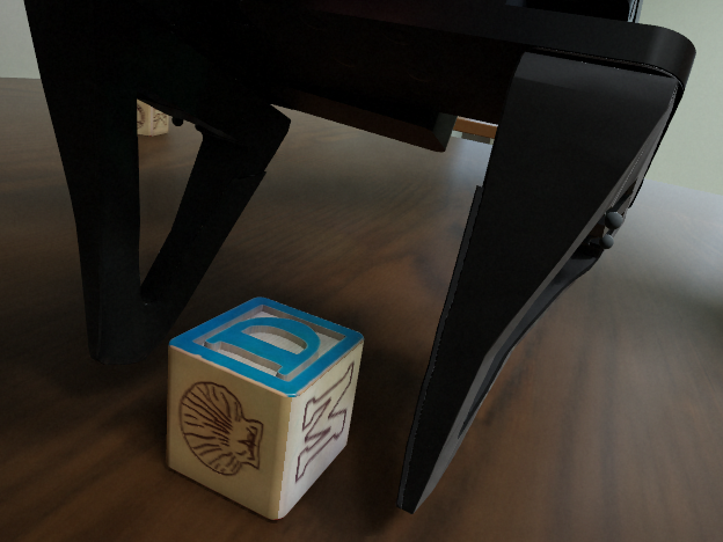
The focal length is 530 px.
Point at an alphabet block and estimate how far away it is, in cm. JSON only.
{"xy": [252, 389], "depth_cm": 9.7}
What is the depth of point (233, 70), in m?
0.160
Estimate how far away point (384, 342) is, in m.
0.181
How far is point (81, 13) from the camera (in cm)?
9.7
